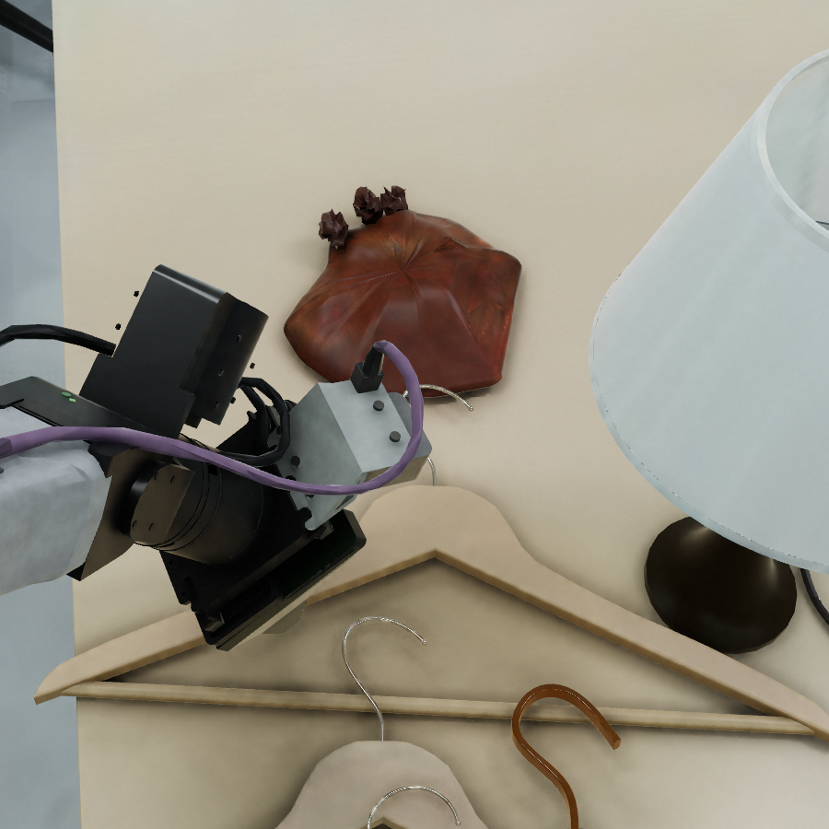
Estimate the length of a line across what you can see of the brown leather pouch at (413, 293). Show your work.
Physical size ≈ 13.7 cm
Edges: (319, 276), (513, 311)
Size in pixels = sqrt((513 - 319)^2 + (311 - 276)^2) = 197 px
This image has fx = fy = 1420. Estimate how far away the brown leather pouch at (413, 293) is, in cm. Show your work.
Distance = focal length * physical size / size in pixels = 1420 * 13.7 / 197 = 98.8 cm
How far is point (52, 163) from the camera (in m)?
2.112
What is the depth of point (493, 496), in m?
0.901
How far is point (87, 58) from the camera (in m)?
1.157
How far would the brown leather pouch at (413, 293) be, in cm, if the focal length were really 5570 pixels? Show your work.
Distance = focal length * physical size / size in pixels = 5570 * 13.7 / 197 = 387.4 cm
